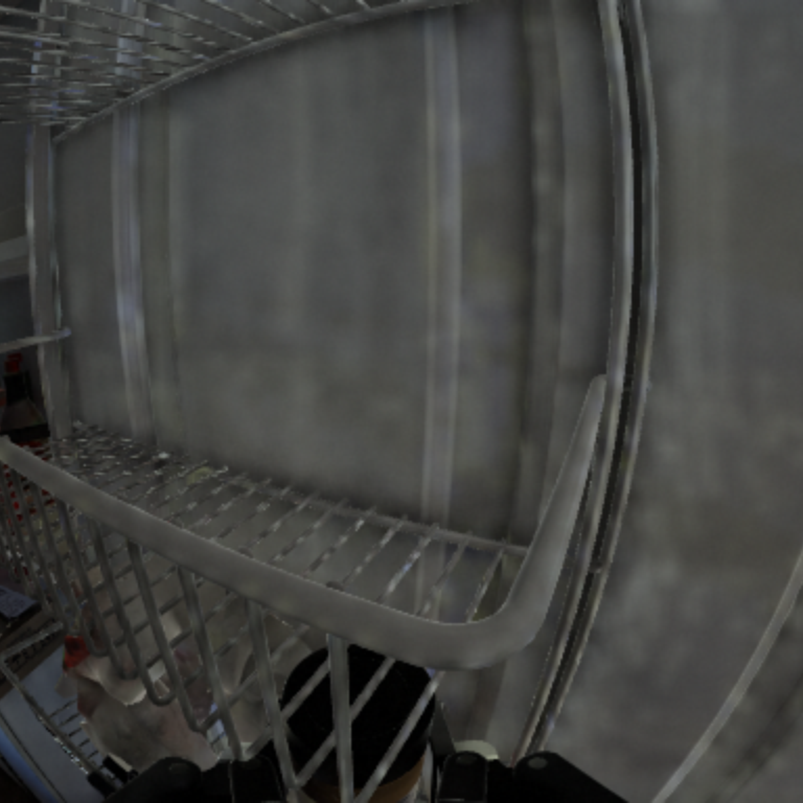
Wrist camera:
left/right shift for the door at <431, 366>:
right by 2.6 cm
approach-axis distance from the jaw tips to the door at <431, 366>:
1.0 cm
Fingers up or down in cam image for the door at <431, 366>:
up
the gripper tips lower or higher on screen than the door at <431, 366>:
lower
